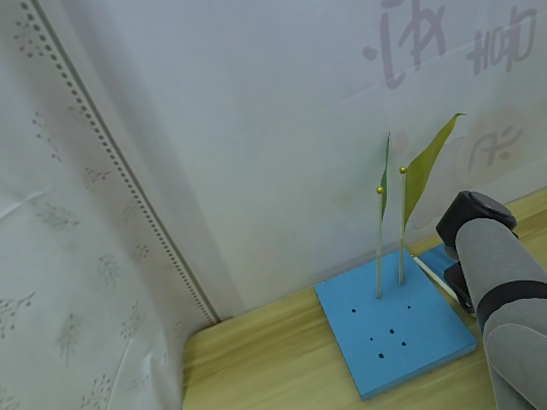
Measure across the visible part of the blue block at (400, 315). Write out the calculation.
Real span: about 19.6 cm
Opposite edges: (337, 344), (442, 297)
Span in the image = sqrt((442 - 337)^2 + (344 - 297)^2) = 115 px
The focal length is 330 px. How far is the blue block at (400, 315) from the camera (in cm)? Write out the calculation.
Distance = focal length * real span / span in the image = 330 * 19.6 / 115 = 56.2 cm
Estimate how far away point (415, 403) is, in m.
0.482
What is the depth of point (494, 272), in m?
0.253
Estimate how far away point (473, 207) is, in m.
0.351
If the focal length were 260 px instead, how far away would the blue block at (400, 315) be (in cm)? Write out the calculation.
Distance = focal length * real span / span in the image = 260 * 19.6 / 115 = 44.3 cm
